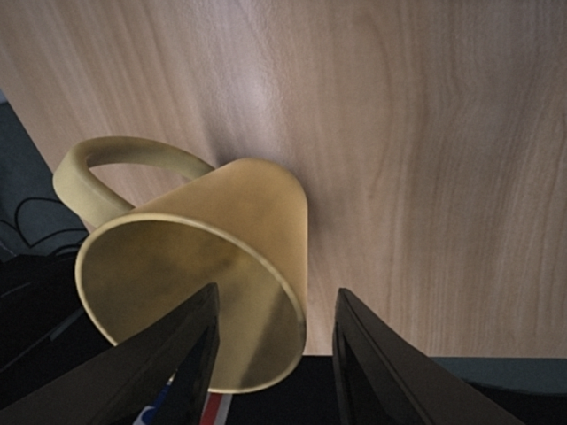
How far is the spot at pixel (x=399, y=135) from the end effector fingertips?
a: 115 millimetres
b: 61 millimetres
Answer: a: 115 millimetres
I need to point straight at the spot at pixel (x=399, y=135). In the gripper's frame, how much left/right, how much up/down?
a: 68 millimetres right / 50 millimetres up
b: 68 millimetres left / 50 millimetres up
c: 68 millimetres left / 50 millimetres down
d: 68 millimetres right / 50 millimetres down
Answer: a: 68 millimetres right / 50 millimetres up
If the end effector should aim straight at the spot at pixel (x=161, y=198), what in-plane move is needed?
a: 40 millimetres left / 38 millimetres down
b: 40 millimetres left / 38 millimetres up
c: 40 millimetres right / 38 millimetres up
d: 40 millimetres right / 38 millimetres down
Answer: b: 40 millimetres left / 38 millimetres up
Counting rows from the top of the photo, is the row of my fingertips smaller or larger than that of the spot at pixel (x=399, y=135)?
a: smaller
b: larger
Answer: b: larger
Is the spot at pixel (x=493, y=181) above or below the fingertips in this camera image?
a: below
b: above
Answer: b: above
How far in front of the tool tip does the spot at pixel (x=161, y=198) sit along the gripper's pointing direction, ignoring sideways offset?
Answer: 8 millimetres
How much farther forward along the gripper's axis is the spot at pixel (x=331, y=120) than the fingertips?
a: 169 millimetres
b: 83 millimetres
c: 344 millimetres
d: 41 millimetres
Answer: b: 83 millimetres
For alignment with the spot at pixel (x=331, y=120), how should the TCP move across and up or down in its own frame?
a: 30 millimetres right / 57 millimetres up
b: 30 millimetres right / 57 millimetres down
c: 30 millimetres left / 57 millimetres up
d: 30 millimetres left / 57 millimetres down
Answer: a: 30 millimetres right / 57 millimetres up
